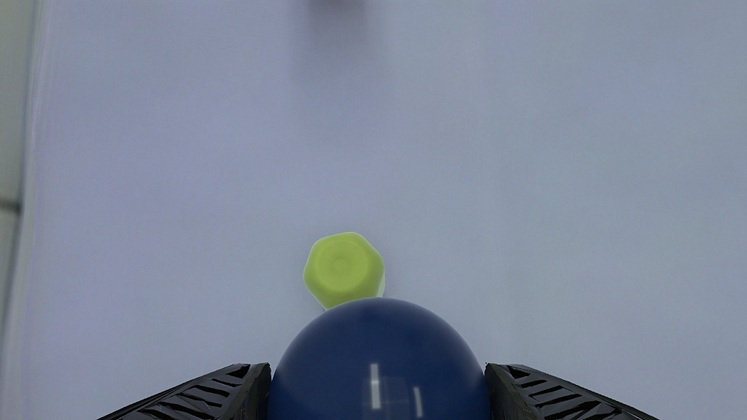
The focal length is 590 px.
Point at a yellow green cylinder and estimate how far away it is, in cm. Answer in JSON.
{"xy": [343, 262], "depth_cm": 14.1}
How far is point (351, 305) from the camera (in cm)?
9.1
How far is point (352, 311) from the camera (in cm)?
8.8
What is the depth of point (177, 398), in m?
0.080
